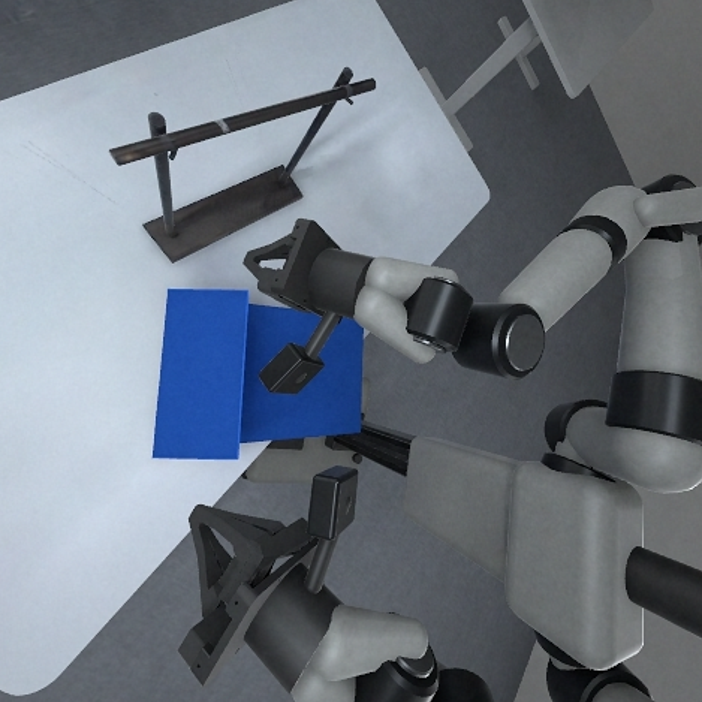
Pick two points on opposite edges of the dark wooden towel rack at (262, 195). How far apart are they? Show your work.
Physical size ≈ 34.8 cm
Edge pixels: (158, 189), (375, 81)
Size in pixels = √((375 - 158)² + (189 - 81)²) = 242 px
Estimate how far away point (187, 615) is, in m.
1.251
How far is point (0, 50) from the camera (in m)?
1.120
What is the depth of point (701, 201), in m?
0.331
